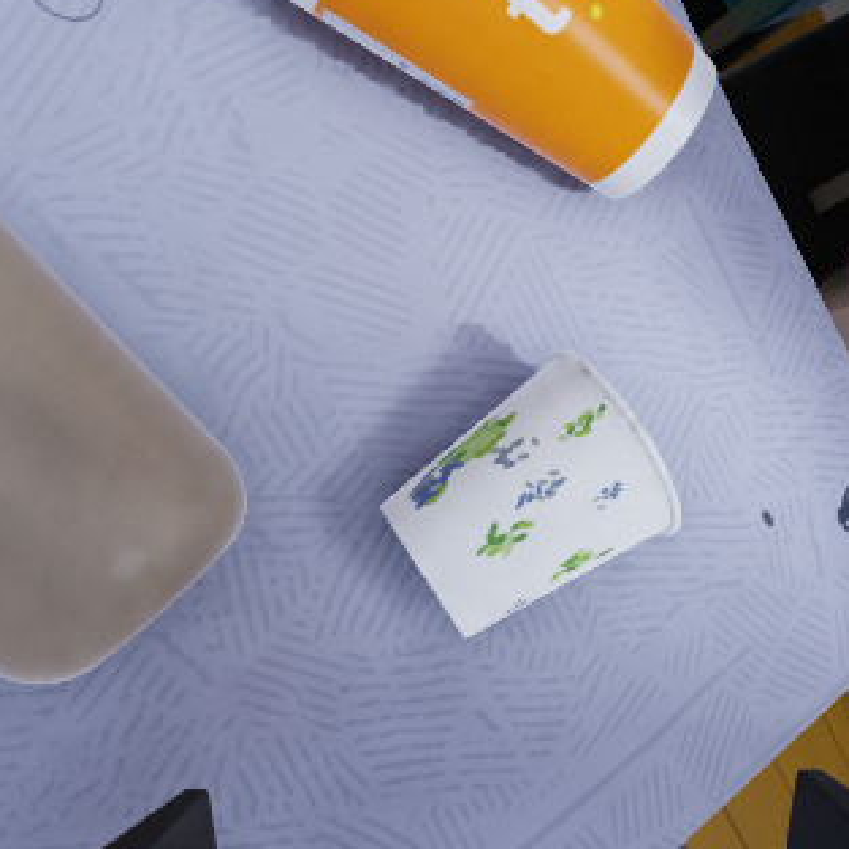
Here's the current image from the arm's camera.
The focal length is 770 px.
Jaw opening for the white paper cup @ 465,527?
Options: 0.04 meters | 0.08 meters
0.08 meters
How far does the camera sit from the white paper cup @ 465,527?
Options: 0.23 meters | 0.35 meters | 0.54 meters
0.23 meters
Compute the norm of the vector from the white paper cup @ 465,527 to the orange paper cup @ 562,23.
Options: 0.10 meters | 0.16 meters | 0.24 meters | 0.06 meters
0.16 meters
